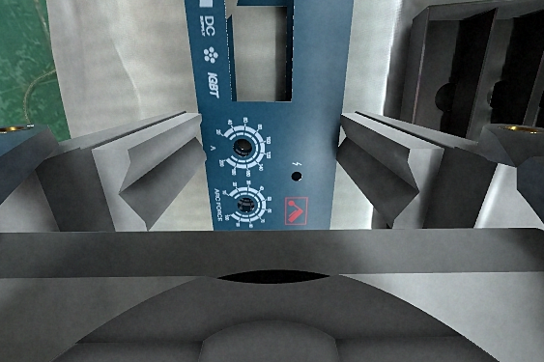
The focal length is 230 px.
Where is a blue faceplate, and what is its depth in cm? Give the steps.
Location: (292, 136)
Edge pixels: (191, 58), (347, 58)
Size in pixels = 347 - 191 = 156 px
Real size ~ 6.2 cm
Depth = focal length * real size / size in pixels = 230 * 6.2 / 156 = 9.1 cm
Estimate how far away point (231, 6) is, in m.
0.10
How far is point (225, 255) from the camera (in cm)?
1.8
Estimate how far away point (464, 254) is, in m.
0.02
